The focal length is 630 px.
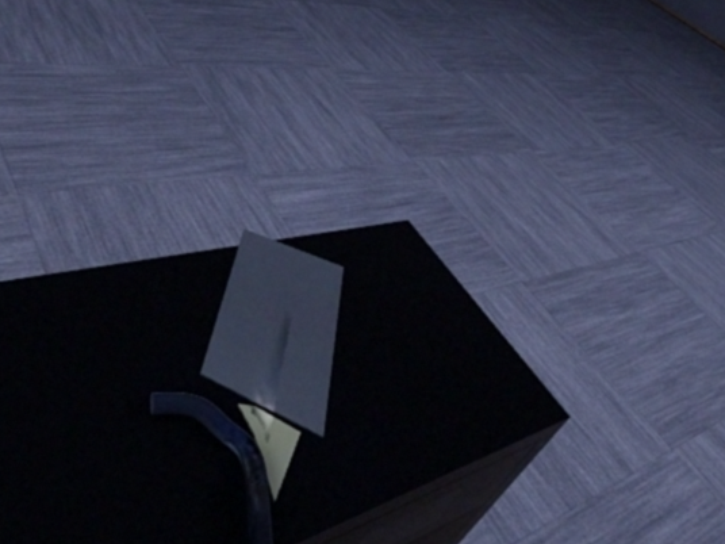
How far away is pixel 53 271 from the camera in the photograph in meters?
1.16

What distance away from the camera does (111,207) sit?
1.32m

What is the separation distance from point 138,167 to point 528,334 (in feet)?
3.11

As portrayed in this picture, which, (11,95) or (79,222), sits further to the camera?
(11,95)

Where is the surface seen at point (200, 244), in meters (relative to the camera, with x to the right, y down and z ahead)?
(-0.331, -0.057, 1.320)

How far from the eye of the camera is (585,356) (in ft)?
4.63

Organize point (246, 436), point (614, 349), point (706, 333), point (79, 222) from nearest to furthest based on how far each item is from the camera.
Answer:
point (246, 436)
point (79, 222)
point (614, 349)
point (706, 333)

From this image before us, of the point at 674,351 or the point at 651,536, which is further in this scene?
the point at 674,351

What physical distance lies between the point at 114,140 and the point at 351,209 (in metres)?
0.57

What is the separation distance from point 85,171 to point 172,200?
0.19 metres

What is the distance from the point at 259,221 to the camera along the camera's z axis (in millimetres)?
1427

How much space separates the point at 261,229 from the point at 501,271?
58.9 centimetres

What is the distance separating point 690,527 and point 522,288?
24.34 inches

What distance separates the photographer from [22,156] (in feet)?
4.46

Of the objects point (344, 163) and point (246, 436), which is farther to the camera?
point (344, 163)

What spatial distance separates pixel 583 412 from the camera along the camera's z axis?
128.4 centimetres

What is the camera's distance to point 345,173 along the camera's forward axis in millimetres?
1666

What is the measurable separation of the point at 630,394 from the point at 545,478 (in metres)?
0.36

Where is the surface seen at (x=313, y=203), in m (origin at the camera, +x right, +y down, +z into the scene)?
(-0.117, -0.163, 1.532)

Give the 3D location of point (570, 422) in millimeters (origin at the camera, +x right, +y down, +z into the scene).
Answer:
(417, 303, 1251)

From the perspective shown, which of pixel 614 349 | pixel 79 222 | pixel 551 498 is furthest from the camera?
pixel 614 349

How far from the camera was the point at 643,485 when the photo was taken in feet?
3.90

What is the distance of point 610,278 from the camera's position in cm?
167.6
